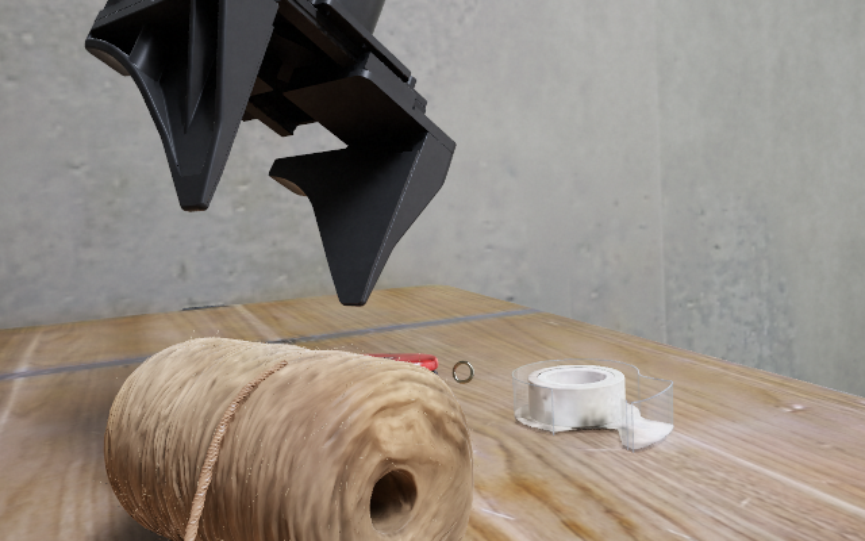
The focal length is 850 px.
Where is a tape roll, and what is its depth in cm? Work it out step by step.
Location: (612, 383)
Edges: (512, 381), (672, 417)
Apparent size = √((672 − 512)² + (417 − 381)²) = 164 px
Real size ≈ 7.3 cm
Distance from the camera = focal length × real size / apparent size = 850 × 7.3 / 164 = 37.8 cm
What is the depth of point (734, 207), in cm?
104.6
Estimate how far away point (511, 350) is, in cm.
55.1
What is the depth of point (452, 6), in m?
0.894
